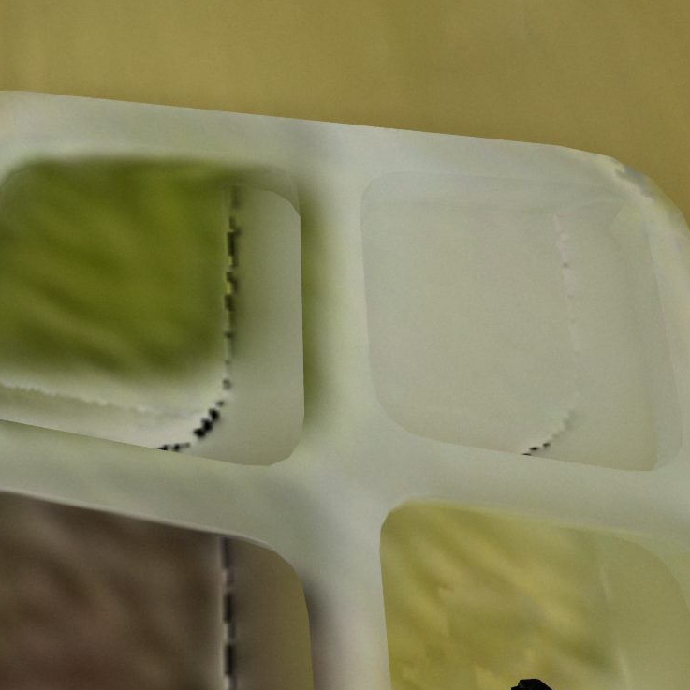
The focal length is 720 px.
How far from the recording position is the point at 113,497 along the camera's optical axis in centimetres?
12.7

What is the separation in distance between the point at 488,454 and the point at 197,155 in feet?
0.295

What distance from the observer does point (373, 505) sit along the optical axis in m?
0.125

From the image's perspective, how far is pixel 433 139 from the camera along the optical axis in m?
0.157

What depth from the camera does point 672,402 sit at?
0.443 feet

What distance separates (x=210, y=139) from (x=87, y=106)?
1.16 inches

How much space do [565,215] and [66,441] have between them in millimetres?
116

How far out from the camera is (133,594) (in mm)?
131

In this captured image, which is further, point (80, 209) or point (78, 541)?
point (80, 209)

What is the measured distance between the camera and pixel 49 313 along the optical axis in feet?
0.509

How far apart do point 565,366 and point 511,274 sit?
24 mm

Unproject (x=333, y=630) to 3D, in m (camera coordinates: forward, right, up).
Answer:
(0.117, -0.002, -0.047)

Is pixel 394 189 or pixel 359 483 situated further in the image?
pixel 394 189

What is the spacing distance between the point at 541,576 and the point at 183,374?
0.265ft

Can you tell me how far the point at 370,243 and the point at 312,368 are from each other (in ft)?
0.126

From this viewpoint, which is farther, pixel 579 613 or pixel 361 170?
pixel 361 170

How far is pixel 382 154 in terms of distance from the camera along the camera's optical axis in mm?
156

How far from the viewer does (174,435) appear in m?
0.144

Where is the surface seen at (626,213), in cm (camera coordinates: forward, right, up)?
(15.3, 6.0, 2.8)

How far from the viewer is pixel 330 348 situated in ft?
0.452

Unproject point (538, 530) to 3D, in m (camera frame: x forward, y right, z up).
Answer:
(0.135, 0.037, -0.035)
